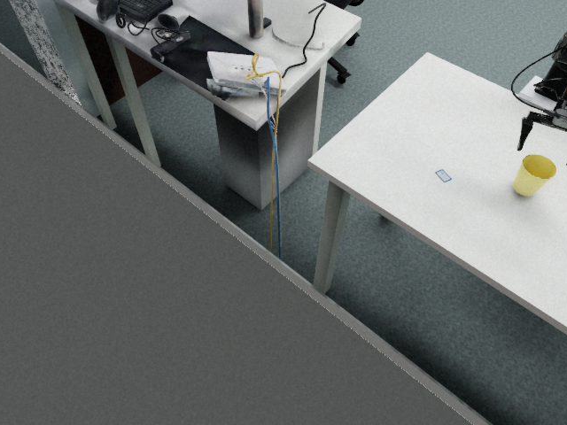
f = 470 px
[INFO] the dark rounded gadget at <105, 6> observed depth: 1.54 m
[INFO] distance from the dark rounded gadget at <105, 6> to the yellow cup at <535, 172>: 1.40 m
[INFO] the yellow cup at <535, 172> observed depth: 1.18 m
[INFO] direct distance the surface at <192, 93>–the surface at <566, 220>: 1.90 m
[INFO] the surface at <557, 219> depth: 1.14 m
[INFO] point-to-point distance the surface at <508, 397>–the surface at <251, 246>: 1.07 m
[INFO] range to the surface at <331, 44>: 1.51 m
